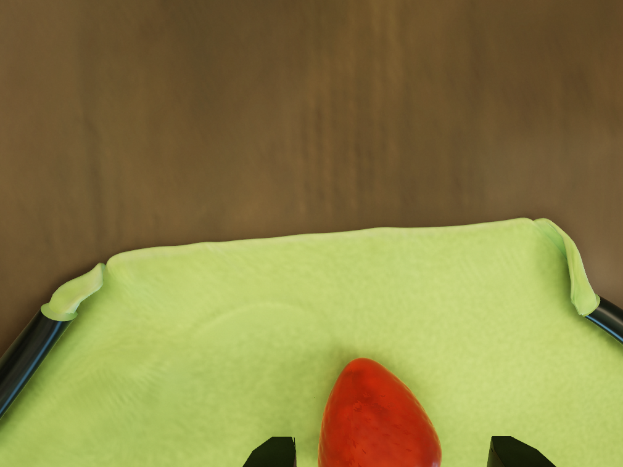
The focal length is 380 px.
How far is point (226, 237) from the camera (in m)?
0.129
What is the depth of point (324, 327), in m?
0.136
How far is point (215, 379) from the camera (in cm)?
13.2
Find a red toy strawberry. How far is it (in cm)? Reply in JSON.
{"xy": [369, 456], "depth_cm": 10.8}
